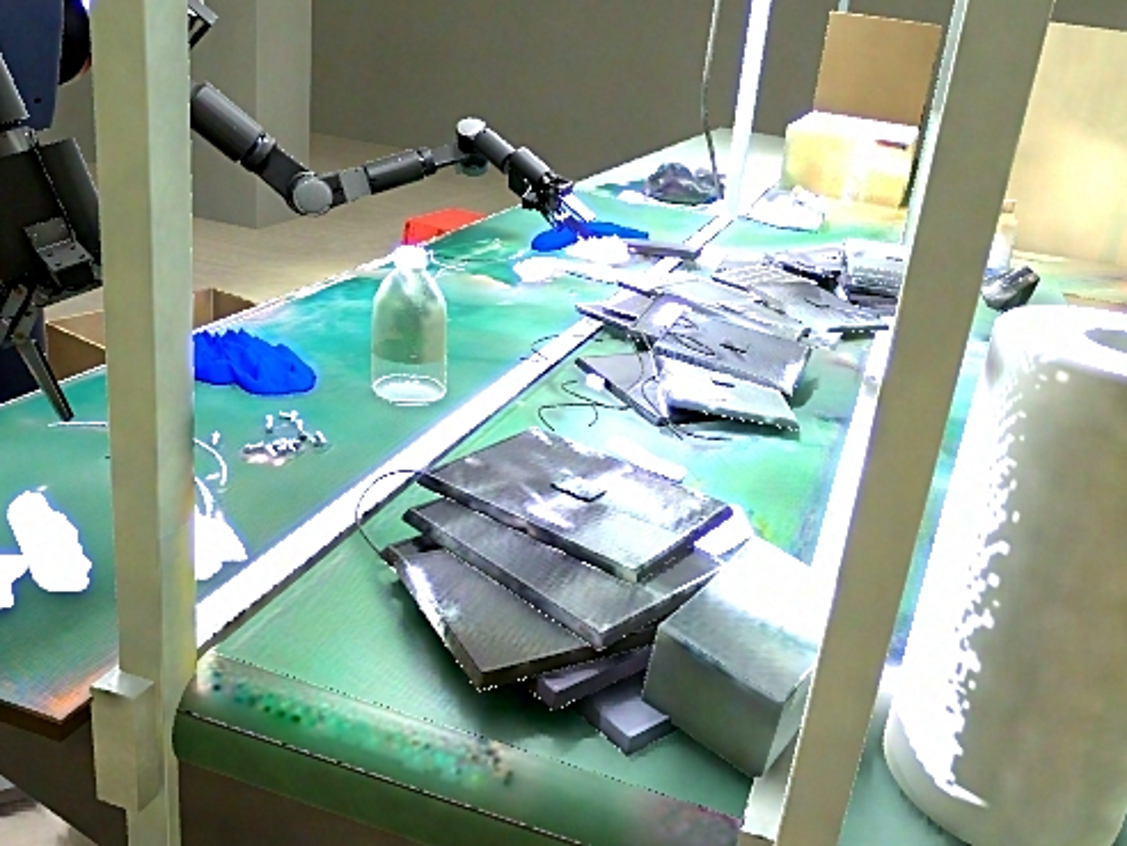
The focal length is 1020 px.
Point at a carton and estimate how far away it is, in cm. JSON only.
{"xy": [823, 152], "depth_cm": 299.3}
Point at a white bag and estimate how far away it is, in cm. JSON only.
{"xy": [782, 216], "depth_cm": 249.8}
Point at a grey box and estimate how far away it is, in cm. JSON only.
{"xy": [731, 627], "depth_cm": 72.2}
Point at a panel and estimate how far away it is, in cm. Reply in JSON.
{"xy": [786, 363], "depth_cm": 141.1}
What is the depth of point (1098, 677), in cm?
59.0
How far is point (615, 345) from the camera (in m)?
1.504
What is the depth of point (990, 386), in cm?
60.6
